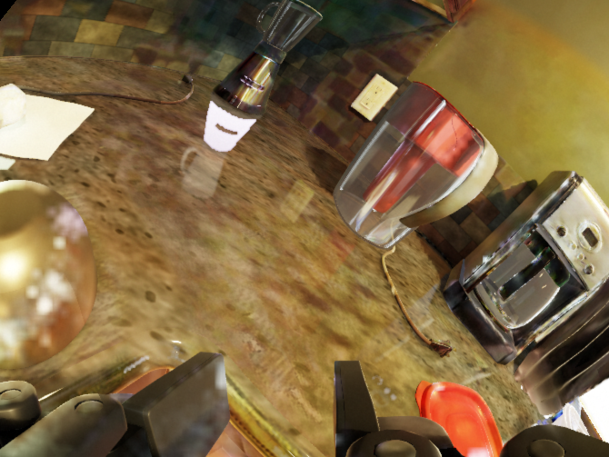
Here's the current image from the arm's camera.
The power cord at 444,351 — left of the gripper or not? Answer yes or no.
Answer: No.
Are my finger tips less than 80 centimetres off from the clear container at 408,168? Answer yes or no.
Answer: Yes.
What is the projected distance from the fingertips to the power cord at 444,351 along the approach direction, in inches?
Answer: The power cord at 444,351: 10.7 inches.
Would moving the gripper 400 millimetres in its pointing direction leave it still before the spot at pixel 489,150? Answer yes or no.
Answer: No.
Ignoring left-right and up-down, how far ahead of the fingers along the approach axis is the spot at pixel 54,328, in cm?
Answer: Roughly 2.1 centimetres ahead of the tips.
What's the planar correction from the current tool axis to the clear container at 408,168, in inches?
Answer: You'd move 4.5 inches right and 6.5 inches up.
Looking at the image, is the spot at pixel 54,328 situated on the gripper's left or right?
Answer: Confirmed: left.
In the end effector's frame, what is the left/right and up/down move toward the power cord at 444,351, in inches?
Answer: Shift 6.2 inches right and 3.0 inches down.
